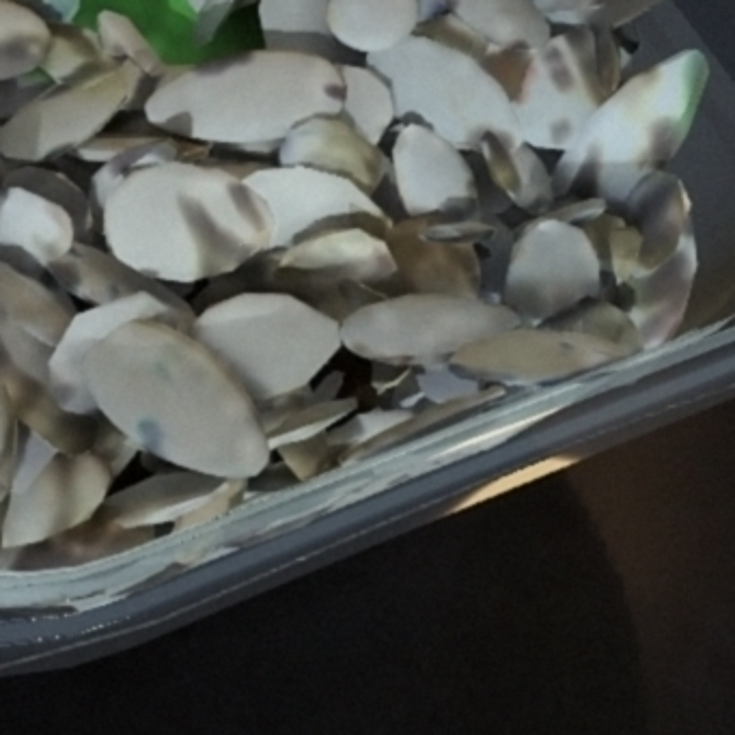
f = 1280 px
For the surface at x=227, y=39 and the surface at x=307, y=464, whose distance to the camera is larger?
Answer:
surface at x=227, y=39
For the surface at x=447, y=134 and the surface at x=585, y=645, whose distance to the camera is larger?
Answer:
surface at x=585, y=645
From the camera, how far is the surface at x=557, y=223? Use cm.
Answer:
15.4
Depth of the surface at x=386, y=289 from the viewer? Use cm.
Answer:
15.0
